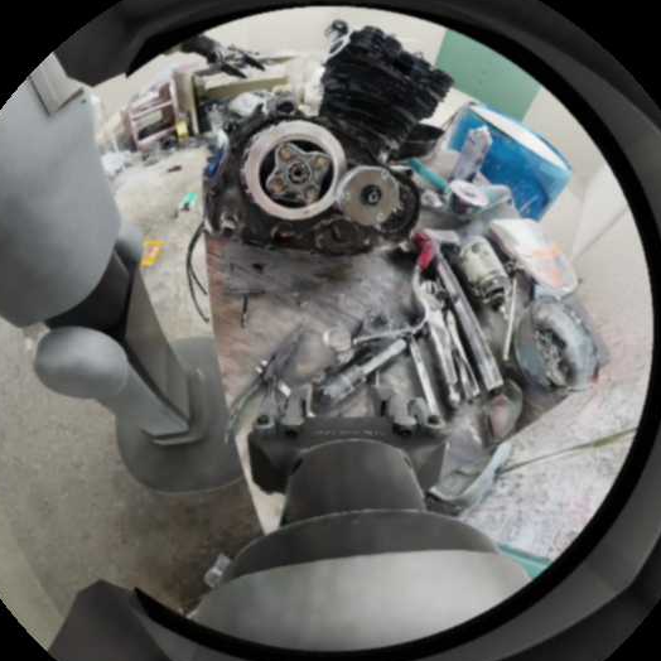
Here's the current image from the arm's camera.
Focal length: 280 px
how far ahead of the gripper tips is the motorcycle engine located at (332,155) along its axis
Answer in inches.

About 2.5 inches.

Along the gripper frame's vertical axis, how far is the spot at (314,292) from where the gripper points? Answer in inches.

Up: 3.5 inches.

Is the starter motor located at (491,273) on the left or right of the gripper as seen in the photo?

Right.

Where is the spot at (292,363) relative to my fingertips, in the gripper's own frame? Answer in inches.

Left: 2.4 inches / down: 0.5 inches / forward: 5.9 inches.

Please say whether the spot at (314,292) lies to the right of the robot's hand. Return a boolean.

False

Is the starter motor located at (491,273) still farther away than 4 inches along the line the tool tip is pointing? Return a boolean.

True

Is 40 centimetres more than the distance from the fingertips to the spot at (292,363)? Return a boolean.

True

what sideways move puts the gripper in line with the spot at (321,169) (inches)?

Left: 0.7 inches.

